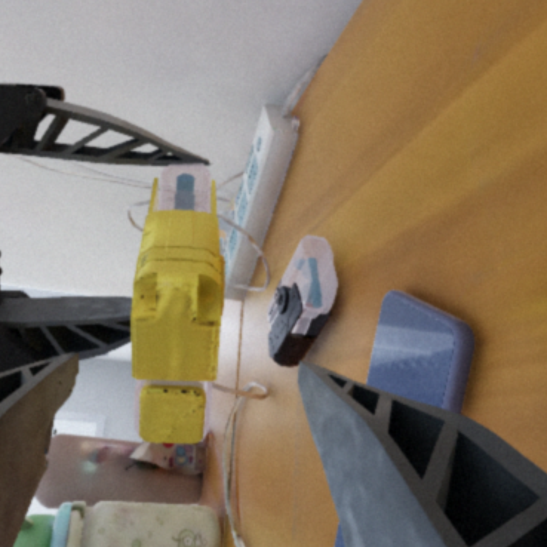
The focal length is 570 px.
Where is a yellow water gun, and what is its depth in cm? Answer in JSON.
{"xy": [165, 263], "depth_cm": 14.5}
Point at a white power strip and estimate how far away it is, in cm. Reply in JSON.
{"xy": [274, 150], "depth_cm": 53.9}
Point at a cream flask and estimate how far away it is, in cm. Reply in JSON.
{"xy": [183, 546], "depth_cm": 55.8}
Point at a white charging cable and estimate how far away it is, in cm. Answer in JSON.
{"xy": [224, 452], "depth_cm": 57.9}
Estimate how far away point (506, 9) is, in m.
0.25
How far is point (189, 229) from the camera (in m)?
0.16
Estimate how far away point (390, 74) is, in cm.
35.6
